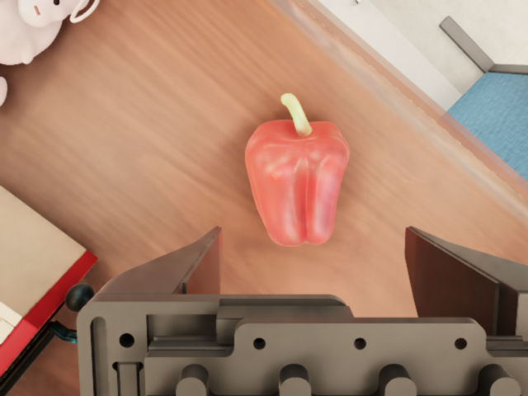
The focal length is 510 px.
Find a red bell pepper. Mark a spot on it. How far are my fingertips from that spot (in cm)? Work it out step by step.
Where the fingertips would meet: at (313, 242), depth ≈ 19.7 cm
Red bell pepper: at (301, 204), depth ≈ 24.3 cm
Ahead = object depth - fingertip depth = 24.3 - 19.7 = 4.6 cm
Right of the fingertips ≈ -0.1 cm
Down from the fingertips ≈ -1.4 cm
Distance = √(ahead² + right² + down²) = √(4.6² + (-0.1)² + (-1.4)²) = 4.8 cm
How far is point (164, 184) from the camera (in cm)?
28.6
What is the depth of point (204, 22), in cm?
26.3
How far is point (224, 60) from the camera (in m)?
0.268
